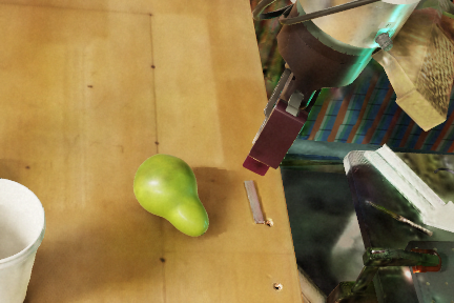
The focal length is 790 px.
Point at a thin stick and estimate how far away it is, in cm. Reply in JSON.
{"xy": [416, 226], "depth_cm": 103.1}
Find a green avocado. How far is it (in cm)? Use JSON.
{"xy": [157, 185], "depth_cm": 79.8}
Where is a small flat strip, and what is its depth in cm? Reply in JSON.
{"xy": [256, 208], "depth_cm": 87.0}
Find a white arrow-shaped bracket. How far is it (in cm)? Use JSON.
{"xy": [450, 214], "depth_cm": 106.2}
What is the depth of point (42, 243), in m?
0.784
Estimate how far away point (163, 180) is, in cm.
79.8
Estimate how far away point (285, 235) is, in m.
0.859
